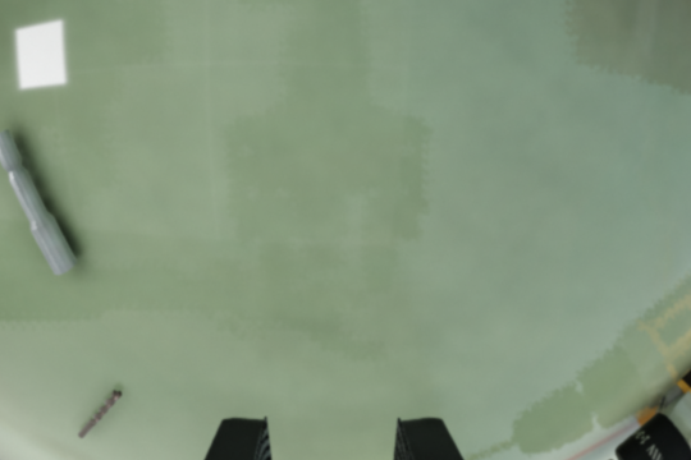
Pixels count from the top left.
### Is the metal socket adaptor positioned to the left or right of the gripper in this frame?
left

### Which is the shorter reach from the fingertips, the point at column 531, row 344 or the point at column 567, row 442?
the point at column 531, row 344

### How much approach distance remains between the fingertips and the metal socket adaptor (cm)?
about 0.8 cm

### How much further along its pointing direction must the tool tip go to reach the level of the point at column 320, row 132 (cm)?
about 0.6 cm

### On the wrist camera, does the arm need to shift up or down to be pointed dead at the metal socket adaptor?
up

